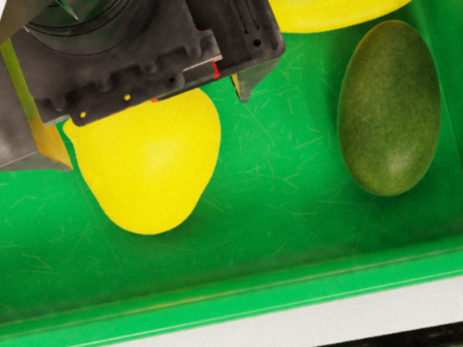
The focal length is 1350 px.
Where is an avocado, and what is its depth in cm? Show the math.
Location: (370, 126)
Edges: (388, 20), (388, 196)
Span in the image = 196 - 20 = 176 px
Actual span ≈ 9.8 cm
Distance from the camera = focal length * actual span / span in the image = 1350 * 9.8 / 176 = 75.2 cm
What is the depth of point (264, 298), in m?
0.681
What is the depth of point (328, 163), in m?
0.761
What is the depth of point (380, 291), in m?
0.688
